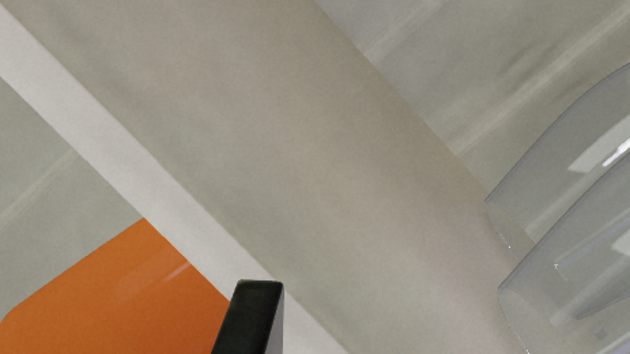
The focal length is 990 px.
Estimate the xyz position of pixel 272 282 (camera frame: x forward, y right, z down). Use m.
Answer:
(0.151, -0.006, 0.016)

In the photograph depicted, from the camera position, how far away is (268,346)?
0.136m

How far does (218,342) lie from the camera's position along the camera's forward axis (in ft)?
0.437

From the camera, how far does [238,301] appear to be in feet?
0.474

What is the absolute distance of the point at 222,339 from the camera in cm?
13.4

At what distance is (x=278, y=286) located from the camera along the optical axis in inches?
5.90

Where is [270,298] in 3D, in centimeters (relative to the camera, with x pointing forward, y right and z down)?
(14.6, -0.7, 1.8)

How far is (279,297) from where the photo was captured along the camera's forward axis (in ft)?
0.483

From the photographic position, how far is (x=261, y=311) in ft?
0.466

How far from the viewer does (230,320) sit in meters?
0.139

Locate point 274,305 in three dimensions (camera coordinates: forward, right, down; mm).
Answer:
(144, -6, 19)

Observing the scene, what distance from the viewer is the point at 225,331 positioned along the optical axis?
0.136m
